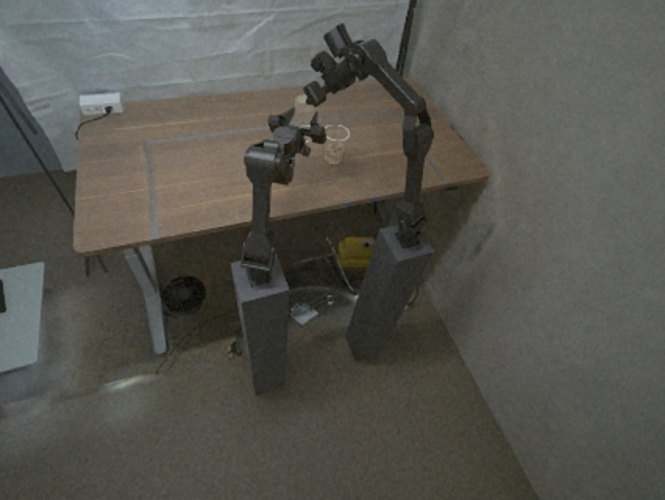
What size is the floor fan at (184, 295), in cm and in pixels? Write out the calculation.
Physical size ~ 19.9 cm
Opposite edges: (184, 276), (184, 315)
Size in the image = 315 - 276 = 39 px
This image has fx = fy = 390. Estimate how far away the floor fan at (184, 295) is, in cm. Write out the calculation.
Distance from the camera = focal length * physical size / size in the image = 390 * 19.9 / 39 = 199.0 cm
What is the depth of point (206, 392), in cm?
176.0
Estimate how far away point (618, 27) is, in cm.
102.5
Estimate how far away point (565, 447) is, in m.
1.465
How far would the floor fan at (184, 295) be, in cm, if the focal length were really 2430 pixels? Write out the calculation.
Distance from the camera = focal length * physical size / size in the image = 2430 * 19.9 / 39 = 1239.9 cm
